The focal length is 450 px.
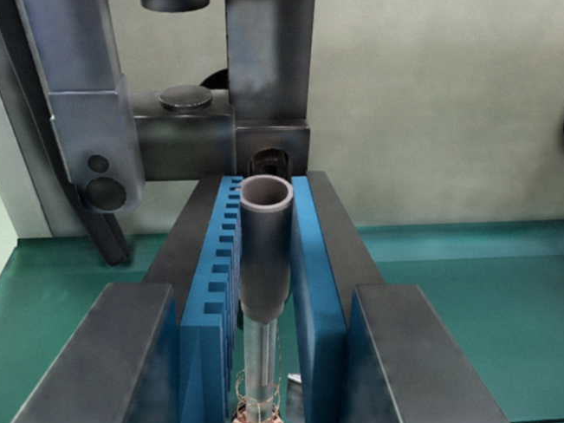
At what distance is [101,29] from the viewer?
0.062 meters

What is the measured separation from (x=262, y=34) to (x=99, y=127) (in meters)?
0.032

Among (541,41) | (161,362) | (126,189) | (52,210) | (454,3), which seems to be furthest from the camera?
(52,210)

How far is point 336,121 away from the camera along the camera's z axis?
1.054 feet

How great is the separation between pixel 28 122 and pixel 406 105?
0.257 m

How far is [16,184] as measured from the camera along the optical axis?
32.5 cm

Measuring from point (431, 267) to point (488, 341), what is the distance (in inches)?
2.82

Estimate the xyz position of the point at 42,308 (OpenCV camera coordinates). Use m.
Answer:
(-0.169, 0.068, 0.312)

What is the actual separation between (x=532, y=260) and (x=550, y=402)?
0.426 feet

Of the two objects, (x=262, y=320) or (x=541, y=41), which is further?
(x=541, y=41)

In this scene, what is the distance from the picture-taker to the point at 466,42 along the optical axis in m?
0.296

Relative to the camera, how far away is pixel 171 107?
82 mm

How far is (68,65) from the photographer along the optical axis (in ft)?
0.213

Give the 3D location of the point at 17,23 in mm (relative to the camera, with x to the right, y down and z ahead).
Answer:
(-145, -103, 245)

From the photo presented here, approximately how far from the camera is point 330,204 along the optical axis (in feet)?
0.235

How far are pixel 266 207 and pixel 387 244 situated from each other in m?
0.316

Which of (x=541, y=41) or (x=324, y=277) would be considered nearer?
(x=324, y=277)

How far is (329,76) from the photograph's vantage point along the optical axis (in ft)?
0.986

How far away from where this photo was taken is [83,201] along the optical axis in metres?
0.079

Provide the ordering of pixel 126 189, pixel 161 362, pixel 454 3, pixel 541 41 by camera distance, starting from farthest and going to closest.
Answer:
pixel 541 41 → pixel 454 3 → pixel 126 189 → pixel 161 362

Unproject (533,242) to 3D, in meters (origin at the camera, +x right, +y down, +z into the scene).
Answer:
(0.210, 0.026, 0.387)

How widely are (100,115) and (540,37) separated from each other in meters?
0.315

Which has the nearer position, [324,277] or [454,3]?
[324,277]
